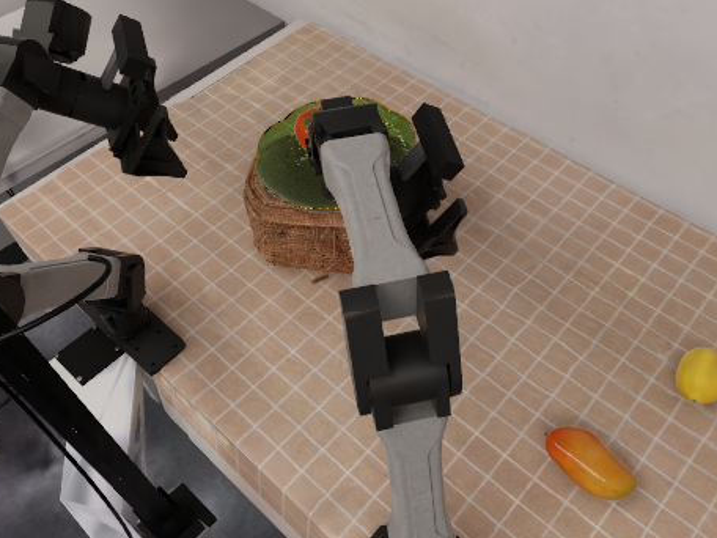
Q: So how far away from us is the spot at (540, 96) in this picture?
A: 120.8 cm.
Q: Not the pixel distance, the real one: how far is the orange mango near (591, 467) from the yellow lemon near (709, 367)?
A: 22.9 cm.
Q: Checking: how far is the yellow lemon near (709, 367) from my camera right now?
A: 88.4 cm.
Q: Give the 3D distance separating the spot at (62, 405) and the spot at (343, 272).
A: 56.3 cm.
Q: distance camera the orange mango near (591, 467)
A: 81.9 cm.
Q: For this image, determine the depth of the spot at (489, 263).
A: 109.2 cm.
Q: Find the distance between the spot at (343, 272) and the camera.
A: 109.1 cm.
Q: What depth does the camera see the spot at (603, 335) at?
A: 99.5 cm.
